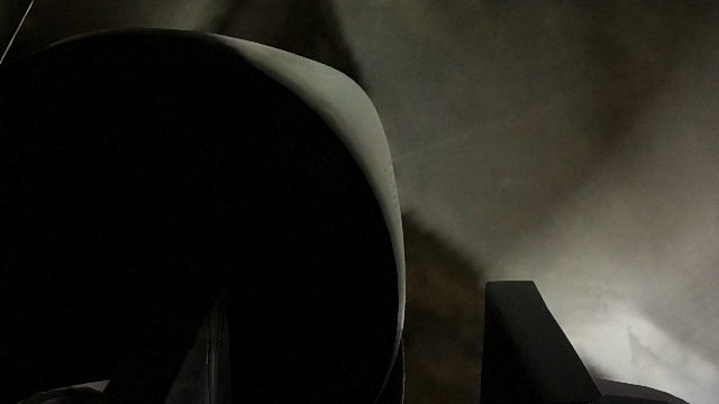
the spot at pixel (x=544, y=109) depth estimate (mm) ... 285
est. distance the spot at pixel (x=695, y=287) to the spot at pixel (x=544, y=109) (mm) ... 84
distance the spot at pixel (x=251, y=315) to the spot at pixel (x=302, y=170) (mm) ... 78
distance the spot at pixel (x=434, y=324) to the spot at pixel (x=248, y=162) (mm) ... 91
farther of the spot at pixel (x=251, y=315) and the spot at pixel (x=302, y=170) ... spot at pixel (x=302, y=170)
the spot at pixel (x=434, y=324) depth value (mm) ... 308
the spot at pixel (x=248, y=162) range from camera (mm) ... 291
